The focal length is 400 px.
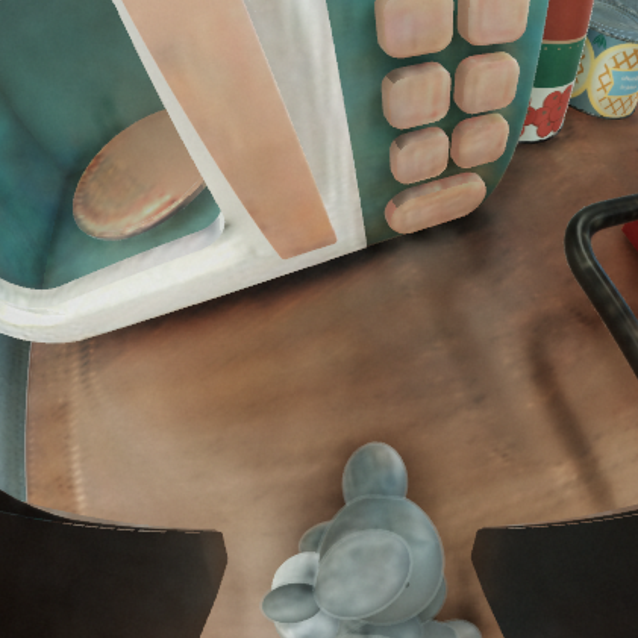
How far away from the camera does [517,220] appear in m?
0.145

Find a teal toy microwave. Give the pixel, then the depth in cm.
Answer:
(211, 100), 6.3 cm

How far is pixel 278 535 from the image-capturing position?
11.6 centimetres

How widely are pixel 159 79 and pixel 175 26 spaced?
0.026 meters

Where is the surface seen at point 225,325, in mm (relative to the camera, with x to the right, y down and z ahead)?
(-37, 3, 152)

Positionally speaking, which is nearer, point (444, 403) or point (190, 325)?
point (444, 403)

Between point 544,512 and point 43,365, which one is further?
point 43,365

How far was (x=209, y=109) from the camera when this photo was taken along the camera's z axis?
0.213 feet

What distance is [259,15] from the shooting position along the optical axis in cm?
6.3

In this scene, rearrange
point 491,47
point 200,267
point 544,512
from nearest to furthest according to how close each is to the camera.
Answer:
point 491,47 → point 544,512 → point 200,267

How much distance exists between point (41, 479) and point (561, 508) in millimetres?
202

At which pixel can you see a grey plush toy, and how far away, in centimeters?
(323,602), 7.2 centimeters

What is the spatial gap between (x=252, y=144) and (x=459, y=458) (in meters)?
0.107

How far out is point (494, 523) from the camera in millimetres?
104

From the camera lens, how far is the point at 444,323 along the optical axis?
0.442 feet

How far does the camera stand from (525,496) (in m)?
0.105

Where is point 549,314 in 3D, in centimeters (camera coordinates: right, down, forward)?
(8.3, 0.0, 12.7)

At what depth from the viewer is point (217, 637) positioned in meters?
0.103

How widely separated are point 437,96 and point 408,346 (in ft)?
0.268
